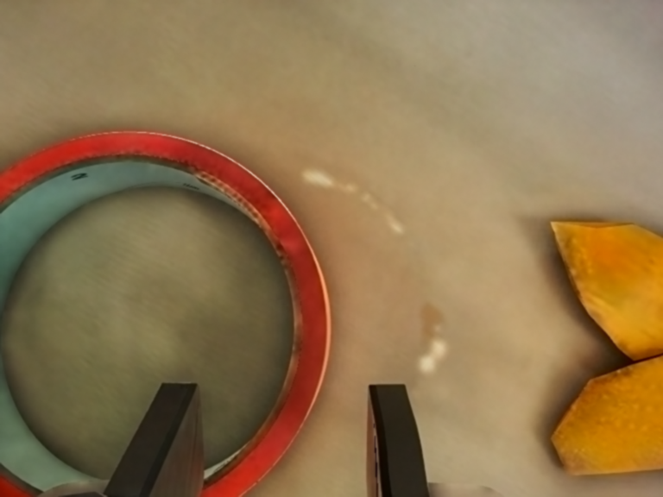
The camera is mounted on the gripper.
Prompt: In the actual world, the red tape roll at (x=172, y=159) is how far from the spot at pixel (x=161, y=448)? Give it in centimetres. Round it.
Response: 8 cm

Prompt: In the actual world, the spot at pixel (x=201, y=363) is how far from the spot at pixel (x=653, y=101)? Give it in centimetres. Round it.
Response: 14 cm

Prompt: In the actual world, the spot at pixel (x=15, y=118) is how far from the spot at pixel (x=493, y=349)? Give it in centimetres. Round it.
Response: 14 cm

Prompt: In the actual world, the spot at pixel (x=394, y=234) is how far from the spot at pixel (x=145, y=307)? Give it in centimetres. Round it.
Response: 7 cm

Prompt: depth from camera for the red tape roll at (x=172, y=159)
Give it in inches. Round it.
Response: 7 in

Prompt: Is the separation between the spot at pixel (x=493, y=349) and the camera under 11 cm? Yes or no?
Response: no

